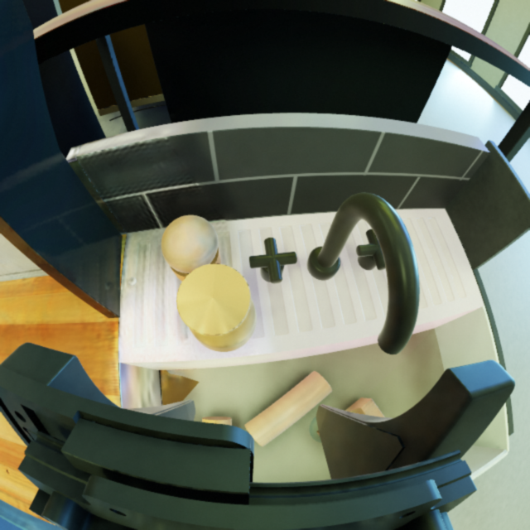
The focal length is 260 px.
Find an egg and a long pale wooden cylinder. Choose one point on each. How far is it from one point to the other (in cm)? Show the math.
Egg: pixel (188, 248), depth ≈ 16.6 cm
Long pale wooden cylinder: pixel (283, 414), depth ≈ 21.8 cm
Offset across the image ≈ 16.3 cm
Depth offset = 21.8 − 16.6 = 5.2 cm
Total distance = √(offset across the image² + depth offset²) = √(16.3² + 5.2²) = 17.1 cm
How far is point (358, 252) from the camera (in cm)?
19.5
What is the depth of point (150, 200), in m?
0.19
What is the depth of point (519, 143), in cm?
38.0
